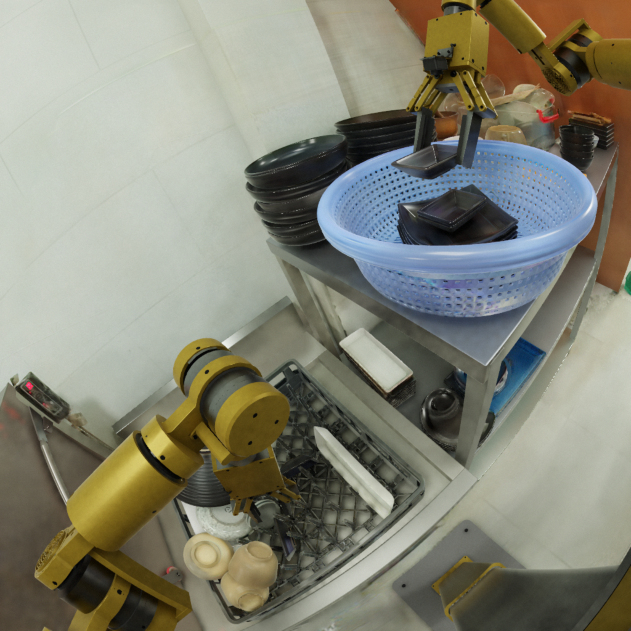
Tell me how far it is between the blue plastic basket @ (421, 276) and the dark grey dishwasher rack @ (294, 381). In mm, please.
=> Around 623 millimetres
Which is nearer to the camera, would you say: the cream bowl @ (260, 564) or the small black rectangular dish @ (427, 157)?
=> The small black rectangular dish
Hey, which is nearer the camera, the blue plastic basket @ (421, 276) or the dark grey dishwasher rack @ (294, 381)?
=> The blue plastic basket
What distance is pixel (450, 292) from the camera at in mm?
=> Around 304 millimetres
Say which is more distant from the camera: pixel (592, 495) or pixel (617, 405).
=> Pixel (617, 405)
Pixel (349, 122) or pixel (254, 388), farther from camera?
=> Pixel (349, 122)
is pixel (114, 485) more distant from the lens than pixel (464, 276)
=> No
